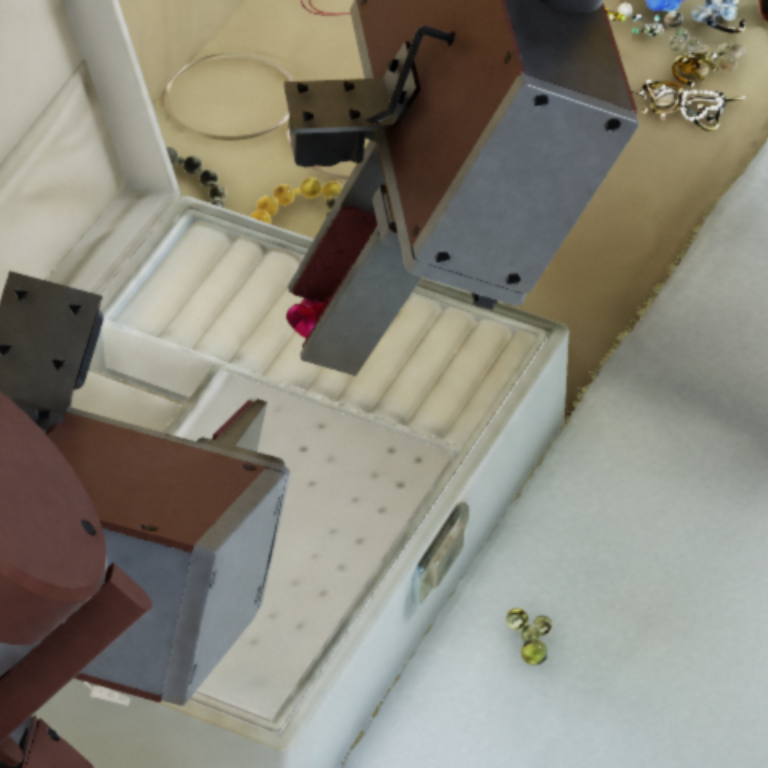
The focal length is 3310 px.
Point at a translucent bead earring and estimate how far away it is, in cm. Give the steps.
Pixel: (728, 56)
Endpoints: (669, 40), (735, 58)
Apparent size = sqrt((735 - 669)**2 + (58 - 40)**2) = 68 px
Physical size ~ 3.1 cm
Distance = focal length * physical size / apparent size = 3310 * 3.1 / 68 = 150.9 cm
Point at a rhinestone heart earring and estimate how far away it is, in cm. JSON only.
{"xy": [722, 101], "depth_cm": 143.9}
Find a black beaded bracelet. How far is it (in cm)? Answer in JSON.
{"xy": [221, 192], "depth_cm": 138.9}
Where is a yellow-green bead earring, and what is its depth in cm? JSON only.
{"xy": [514, 621], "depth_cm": 120.8}
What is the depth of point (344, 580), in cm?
116.7
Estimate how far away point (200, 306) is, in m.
1.267
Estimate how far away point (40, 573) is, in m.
0.673
